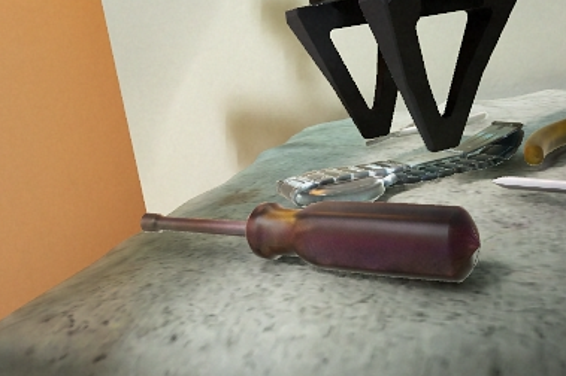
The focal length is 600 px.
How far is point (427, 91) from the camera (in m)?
0.253
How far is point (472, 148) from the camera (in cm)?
29.3
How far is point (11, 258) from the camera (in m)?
2.042
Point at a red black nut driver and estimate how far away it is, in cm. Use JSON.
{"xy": [350, 243], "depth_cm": 17.7}
